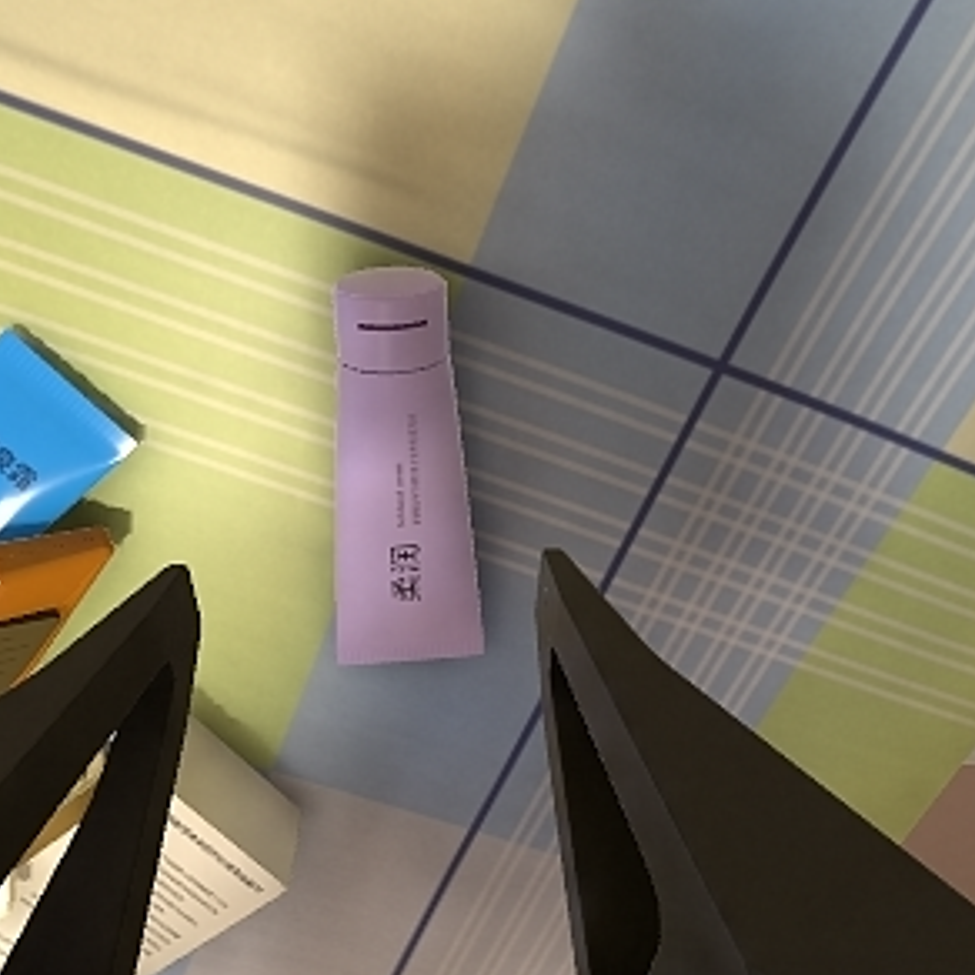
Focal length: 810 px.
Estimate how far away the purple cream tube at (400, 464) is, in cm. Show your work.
True span ≈ 3.4 cm
Opposite edges: (337, 466), (463, 464)
Apparent span = √((463 − 337)² + (466 − 464)²) = 126 px
Distance from the camera = focal length × true span / apparent span = 810 × 3.4 / 126 = 21.9 cm
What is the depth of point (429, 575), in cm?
23.3
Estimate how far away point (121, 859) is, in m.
0.105
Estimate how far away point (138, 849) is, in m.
0.106
